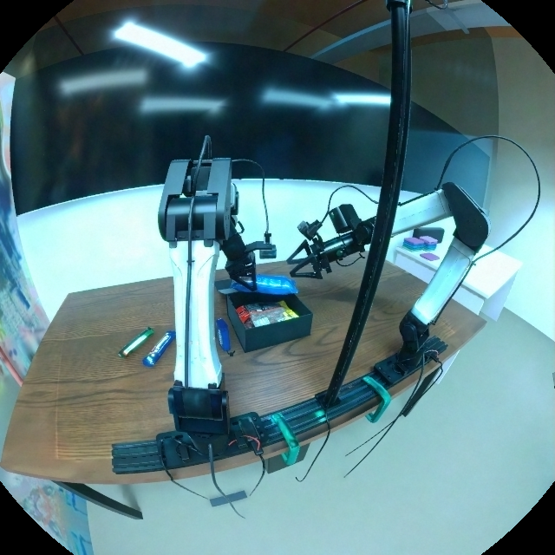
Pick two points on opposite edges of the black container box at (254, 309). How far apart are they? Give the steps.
Physical size ~ 21.9 cm
Edge pixels: (228, 317), (298, 298)
Apparent size = sqrt((298 - 228)**2 + (317 - 298)**2) = 73 px
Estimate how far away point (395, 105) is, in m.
0.188
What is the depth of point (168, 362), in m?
0.535
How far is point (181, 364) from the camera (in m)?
0.283
